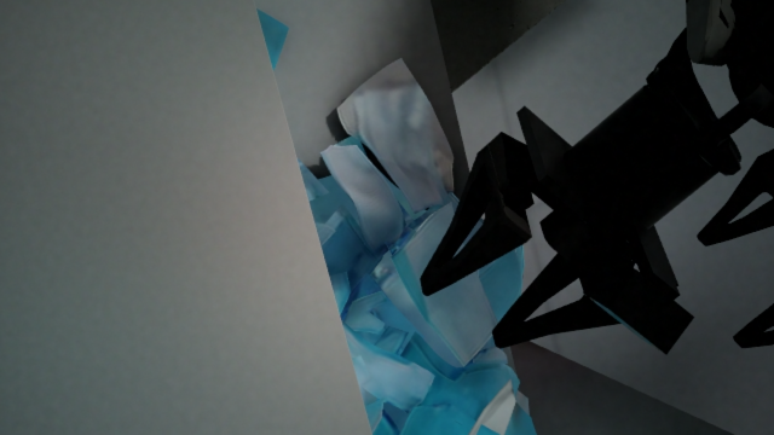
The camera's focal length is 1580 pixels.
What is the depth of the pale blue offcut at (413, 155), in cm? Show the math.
Actual span ≈ 8.5 cm
Edge pixels: (365, 82), (443, 199)
Apparent span = √((443 - 365)² + (199 - 82)²) = 141 px
Distance = focal length × actual span / apparent span = 1580 × 8.5 / 141 = 95.2 cm
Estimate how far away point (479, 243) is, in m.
0.781
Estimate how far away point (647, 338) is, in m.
0.726
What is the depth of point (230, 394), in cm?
50.7
